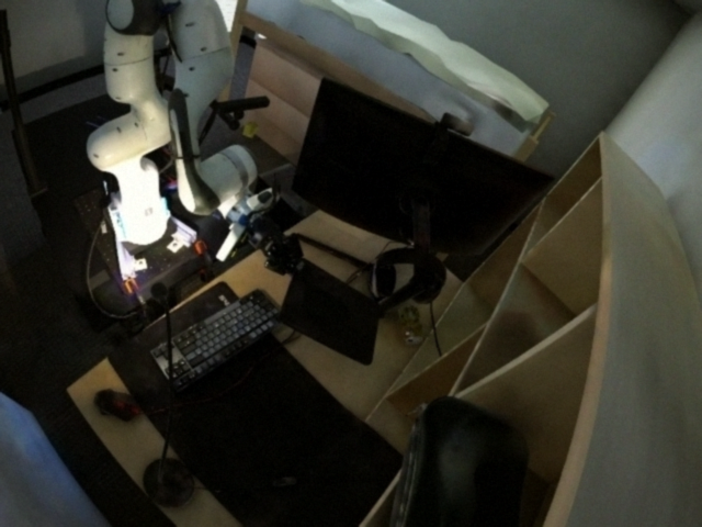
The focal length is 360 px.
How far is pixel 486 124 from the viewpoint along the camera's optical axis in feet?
5.420

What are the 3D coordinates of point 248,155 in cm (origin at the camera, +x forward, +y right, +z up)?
(70.4, -21.2, 22.3)

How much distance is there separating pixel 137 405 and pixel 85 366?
0.932 metres

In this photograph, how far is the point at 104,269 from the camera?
2.984ft

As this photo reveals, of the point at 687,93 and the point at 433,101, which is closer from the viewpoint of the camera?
the point at 687,93

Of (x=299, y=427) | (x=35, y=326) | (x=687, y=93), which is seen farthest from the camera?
(x=35, y=326)

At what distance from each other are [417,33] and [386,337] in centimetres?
180.1

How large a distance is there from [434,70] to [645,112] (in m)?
1.199

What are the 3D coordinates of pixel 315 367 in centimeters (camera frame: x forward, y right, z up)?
(95.1, -9.7, -28.1)

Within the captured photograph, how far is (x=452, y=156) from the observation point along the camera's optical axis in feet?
2.790

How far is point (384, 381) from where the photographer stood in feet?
3.261

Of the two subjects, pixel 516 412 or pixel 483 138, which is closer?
pixel 516 412

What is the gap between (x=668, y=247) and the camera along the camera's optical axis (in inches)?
17.93

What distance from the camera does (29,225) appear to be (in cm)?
153.3

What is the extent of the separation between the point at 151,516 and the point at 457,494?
1424 mm

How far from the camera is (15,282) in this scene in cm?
133.2

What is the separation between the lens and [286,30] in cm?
201.1
